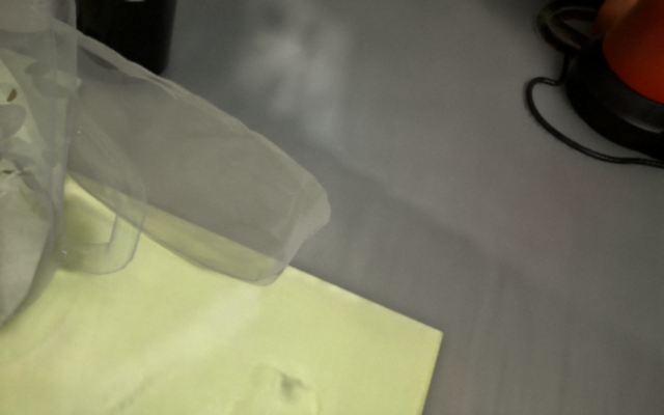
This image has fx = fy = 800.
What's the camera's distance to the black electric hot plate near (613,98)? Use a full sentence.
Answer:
The black electric hot plate near (613,98) has a depth from the camera of 26.7 inches.
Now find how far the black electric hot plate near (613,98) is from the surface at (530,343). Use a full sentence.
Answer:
Between the surface at (530,343) and the black electric hot plate near (613,98), the distance is 9.8 inches.
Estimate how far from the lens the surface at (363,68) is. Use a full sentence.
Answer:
The photo places the surface at (363,68) at a depth of 26.7 inches.
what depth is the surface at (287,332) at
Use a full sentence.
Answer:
Seen from the camera, the surface at (287,332) lies at a depth of 19.9 inches.
